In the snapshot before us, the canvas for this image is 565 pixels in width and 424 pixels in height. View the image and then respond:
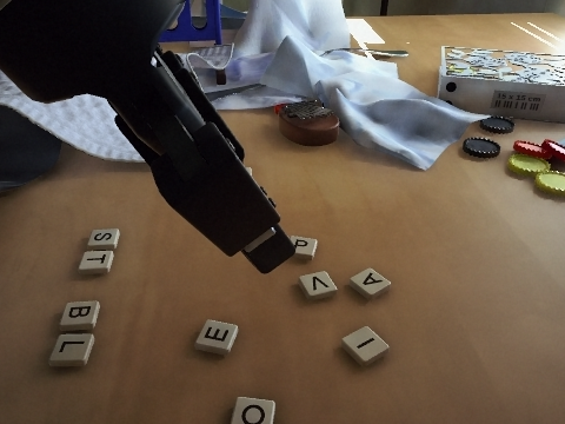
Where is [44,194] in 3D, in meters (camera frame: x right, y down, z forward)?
(-0.188, -0.013, 0.397)

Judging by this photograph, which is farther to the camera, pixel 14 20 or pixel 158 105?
pixel 158 105

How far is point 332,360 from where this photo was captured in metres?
0.27

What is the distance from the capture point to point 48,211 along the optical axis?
1.238 feet

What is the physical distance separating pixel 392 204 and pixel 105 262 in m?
0.21

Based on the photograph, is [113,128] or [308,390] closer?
[308,390]

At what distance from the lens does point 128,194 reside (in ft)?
1.31

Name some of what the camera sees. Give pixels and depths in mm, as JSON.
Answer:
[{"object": "white box", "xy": [469, 92], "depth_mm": 524}, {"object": "crumpled cloth", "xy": [406, 117], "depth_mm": 495}, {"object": "yellow disc", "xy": [514, 164], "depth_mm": 432}, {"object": "letter tile", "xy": [369, 278], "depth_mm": 312}]

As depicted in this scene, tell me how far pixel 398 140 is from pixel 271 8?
31.8 centimetres

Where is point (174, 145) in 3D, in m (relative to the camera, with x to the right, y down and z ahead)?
(-0.036, -0.022, 0.167)

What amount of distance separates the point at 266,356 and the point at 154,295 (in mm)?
82

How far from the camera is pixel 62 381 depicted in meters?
0.25

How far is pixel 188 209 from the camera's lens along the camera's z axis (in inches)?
6.51

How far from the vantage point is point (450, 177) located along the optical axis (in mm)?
427

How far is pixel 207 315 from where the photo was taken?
0.29m

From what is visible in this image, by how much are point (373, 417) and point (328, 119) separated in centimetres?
30.5

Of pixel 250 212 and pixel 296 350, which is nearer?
pixel 250 212

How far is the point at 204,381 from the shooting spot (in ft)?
0.83
